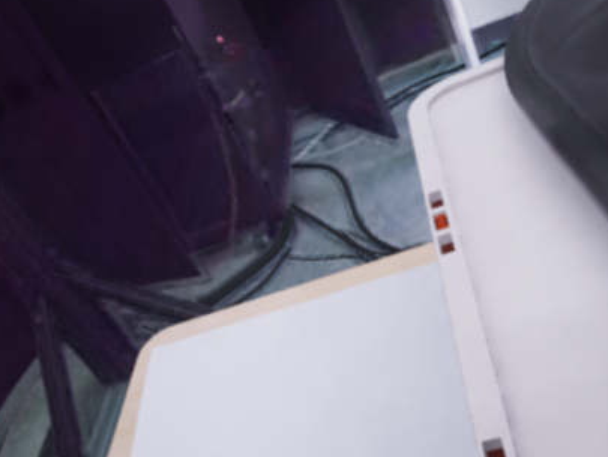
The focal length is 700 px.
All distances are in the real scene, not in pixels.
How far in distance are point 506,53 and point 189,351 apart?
34.6cm

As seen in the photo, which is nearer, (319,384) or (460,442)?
(460,442)

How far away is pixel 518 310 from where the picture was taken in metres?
0.196

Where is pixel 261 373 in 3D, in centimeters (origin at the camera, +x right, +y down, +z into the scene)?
(-2.9, 10.1, 48.4)

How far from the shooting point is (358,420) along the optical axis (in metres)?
0.416

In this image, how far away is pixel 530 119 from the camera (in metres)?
0.238

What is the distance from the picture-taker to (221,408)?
1.554 ft

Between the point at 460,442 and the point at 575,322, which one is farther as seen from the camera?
the point at 460,442

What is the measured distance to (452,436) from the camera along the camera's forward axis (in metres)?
0.379

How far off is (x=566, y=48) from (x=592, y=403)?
0.506ft

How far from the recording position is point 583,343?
0.178m

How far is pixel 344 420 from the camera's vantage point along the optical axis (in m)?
0.420

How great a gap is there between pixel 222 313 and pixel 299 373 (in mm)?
143

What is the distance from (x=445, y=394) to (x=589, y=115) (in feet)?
0.760

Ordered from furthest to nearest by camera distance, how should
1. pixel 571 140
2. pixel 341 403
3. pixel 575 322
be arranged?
pixel 341 403
pixel 571 140
pixel 575 322

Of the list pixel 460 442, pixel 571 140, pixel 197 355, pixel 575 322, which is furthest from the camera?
pixel 197 355

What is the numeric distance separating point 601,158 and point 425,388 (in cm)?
24.5

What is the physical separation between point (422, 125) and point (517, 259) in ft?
0.320

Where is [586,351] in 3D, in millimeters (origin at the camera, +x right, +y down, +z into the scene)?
(71, 31, 176)

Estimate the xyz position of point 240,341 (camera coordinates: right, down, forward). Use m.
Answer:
(-0.047, 0.085, 0.521)

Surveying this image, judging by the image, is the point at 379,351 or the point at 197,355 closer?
the point at 379,351

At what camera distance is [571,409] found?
0.165 m

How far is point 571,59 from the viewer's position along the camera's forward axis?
0.853ft
